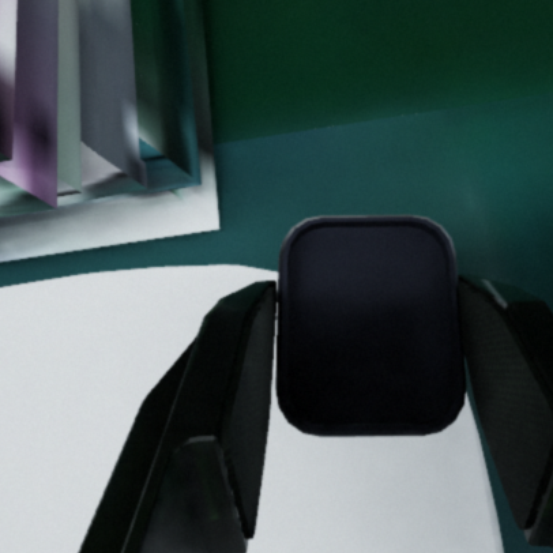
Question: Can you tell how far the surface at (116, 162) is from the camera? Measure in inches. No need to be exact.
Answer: 6 in

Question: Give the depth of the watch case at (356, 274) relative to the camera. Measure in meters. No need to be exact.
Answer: 0.10 m

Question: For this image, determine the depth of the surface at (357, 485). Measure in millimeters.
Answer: 147 mm

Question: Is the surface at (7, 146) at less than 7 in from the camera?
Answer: yes

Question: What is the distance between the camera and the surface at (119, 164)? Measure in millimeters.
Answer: 152 mm

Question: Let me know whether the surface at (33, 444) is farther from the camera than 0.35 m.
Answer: no

